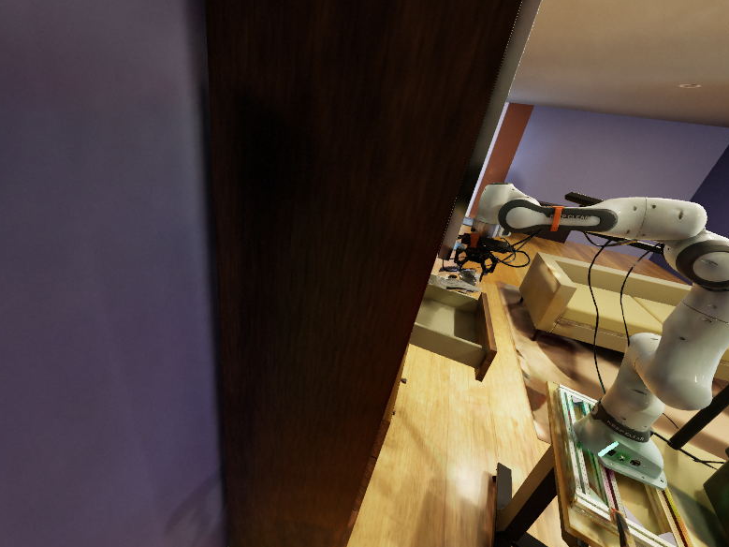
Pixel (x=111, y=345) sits 14.9 inches from the camera.
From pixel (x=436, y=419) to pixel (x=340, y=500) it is 51.9 inches.
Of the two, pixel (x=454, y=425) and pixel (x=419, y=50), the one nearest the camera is pixel (x=419, y=50).
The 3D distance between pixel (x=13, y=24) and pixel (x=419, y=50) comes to 15.0 inches.
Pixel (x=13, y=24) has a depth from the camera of 7.5 inches.
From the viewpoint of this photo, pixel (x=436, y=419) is 74.8 inches away.
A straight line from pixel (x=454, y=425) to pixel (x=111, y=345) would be 76.4 inches long.
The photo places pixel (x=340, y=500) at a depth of 28.6 inches.
